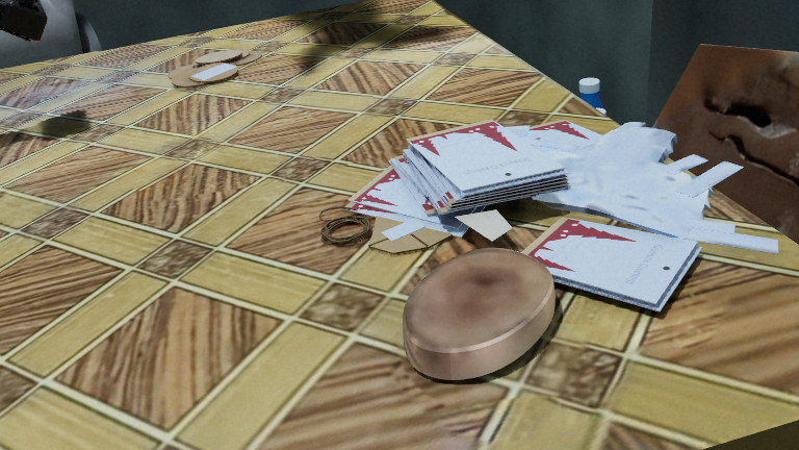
Determine the physical width of the thick brown disc at (486,320).
=> around 83 mm
In the actual world, the white printed card at (384,191) is how far from the white printed cards at (621,249)?
=> around 170 mm
Checking: how far is the white printed card at (384,191) from my camera right now?
=> around 484 mm
